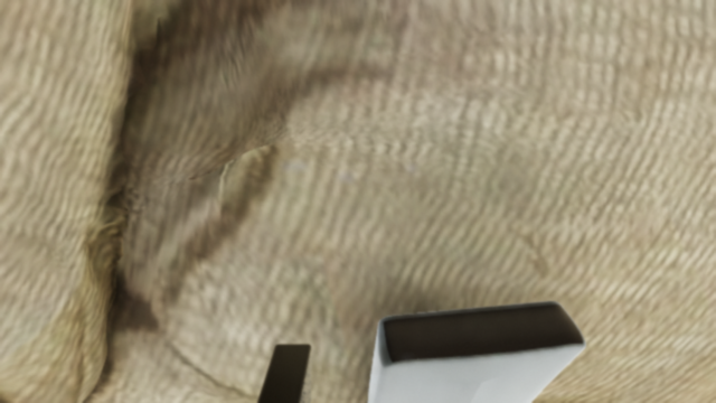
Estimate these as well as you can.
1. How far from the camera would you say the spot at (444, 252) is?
approximately 8 inches
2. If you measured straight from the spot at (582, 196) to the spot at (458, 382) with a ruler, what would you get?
approximately 2 inches
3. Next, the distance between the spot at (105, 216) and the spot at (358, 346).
approximately 3 inches
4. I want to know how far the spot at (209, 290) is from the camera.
approximately 8 inches
